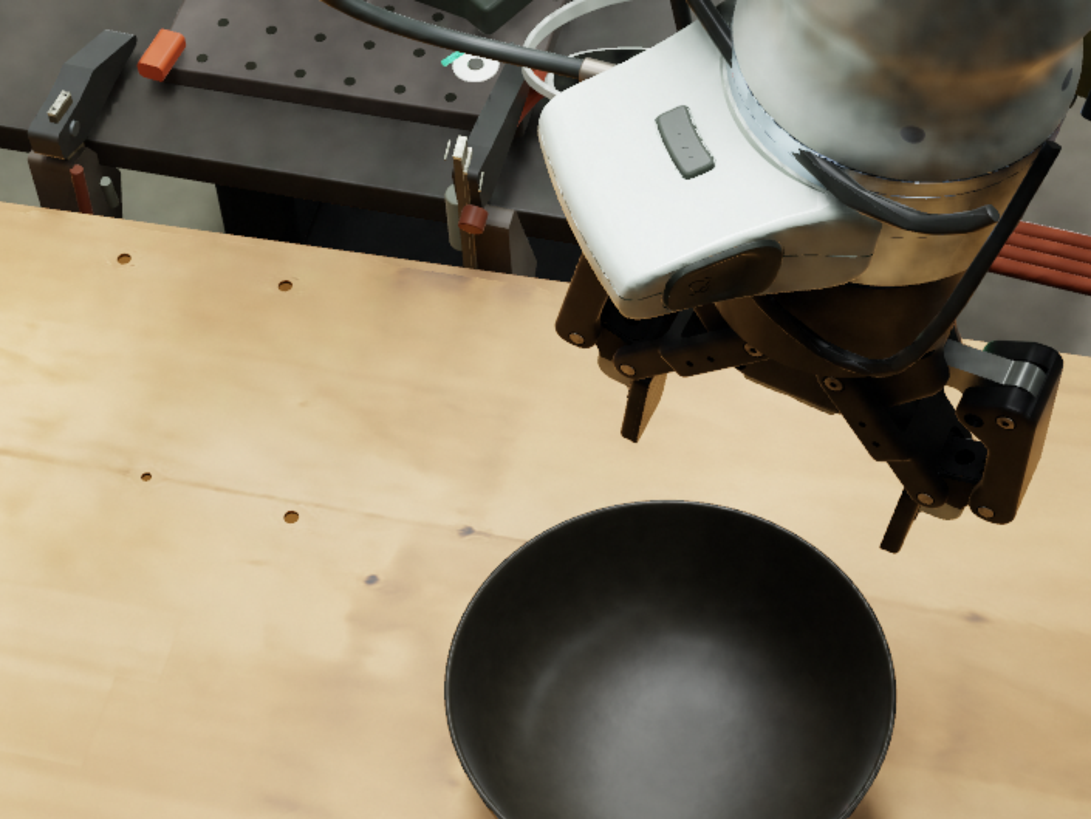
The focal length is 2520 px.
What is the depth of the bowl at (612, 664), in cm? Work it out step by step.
Real span ~ 17.1 cm
Edges: (444, 695), (896, 695)
Span in the image = 896 - 444 = 452 px
Distance from the camera = focal length * real span / span in the image = 2520 * 17.1 / 452 = 95.3 cm
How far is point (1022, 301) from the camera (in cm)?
208.0
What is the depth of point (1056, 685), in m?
1.017
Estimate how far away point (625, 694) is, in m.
1.027
